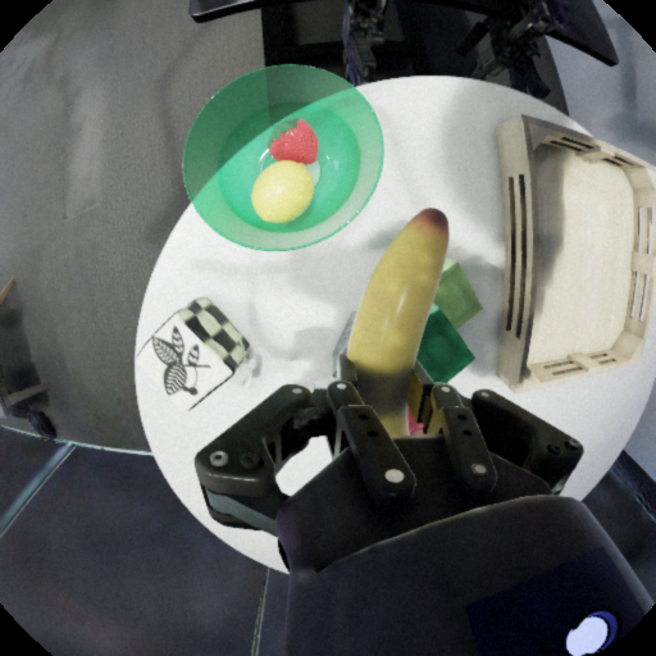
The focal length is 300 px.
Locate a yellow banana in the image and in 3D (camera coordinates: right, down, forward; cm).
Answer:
[402,264], at (3.5, -3.0, 13.4)

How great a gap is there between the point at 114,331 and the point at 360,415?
4.626 feet

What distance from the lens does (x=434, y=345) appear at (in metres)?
0.207

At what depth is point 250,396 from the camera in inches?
13.51

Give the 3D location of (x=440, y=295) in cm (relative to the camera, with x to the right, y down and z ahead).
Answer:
(10.0, -2.9, 25.0)

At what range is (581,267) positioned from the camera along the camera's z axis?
281 mm

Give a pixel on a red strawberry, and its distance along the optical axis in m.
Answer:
(300, 135), 0.215 m

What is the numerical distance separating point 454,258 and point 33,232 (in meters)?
1.838

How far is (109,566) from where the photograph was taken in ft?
2.094

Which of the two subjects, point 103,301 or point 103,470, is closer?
point 103,301

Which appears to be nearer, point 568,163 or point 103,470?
point 568,163

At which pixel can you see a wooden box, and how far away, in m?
[581, 318], 0.303 m

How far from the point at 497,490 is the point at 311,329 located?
0.262 meters

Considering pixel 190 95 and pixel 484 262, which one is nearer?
pixel 484 262

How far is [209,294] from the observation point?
303mm

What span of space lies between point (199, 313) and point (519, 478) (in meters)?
0.274

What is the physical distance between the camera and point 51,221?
3.026 feet

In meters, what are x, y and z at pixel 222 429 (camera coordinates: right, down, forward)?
(-0.141, 0.136, 0.361)

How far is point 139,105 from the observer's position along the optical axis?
79.0 centimetres

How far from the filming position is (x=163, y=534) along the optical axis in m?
0.845
